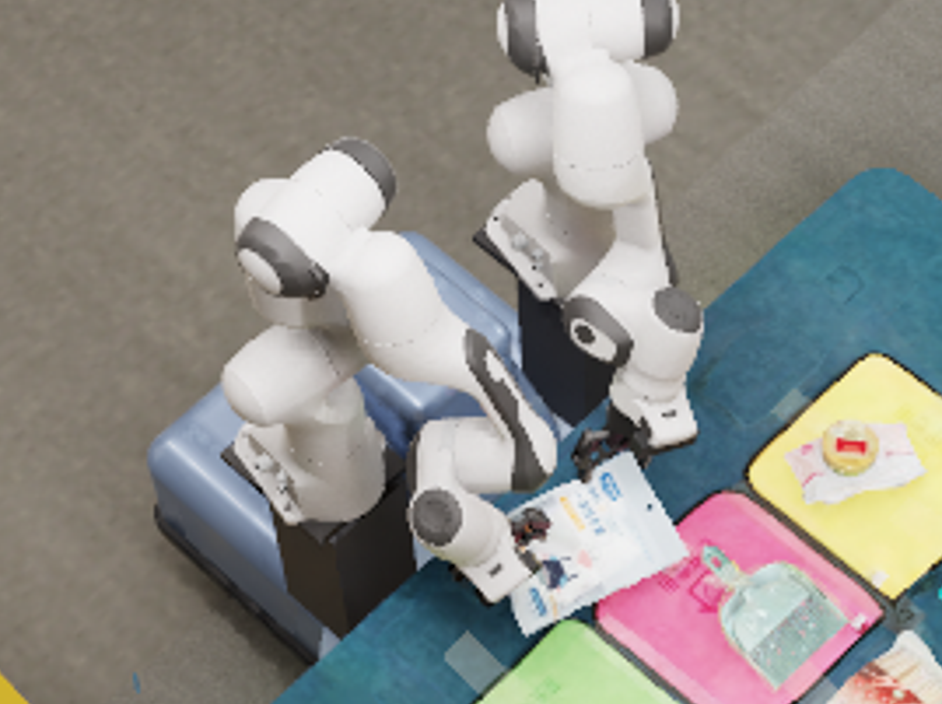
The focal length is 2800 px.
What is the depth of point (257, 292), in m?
3.430
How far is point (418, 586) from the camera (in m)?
3.810
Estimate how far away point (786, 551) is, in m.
3.804
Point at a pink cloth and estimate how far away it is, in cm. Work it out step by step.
Position in the image: (674, 618)
Edge pixels: (667, 567), (829, 703)
Size in pixels = sqrt((829 - 667)^2 + (703 - 567)^2) = 212 px
True size: about 29.0 cm
Distance = focal length * true size / size in pixels = 2800 * 29.0 / 212 = 383.0 cm
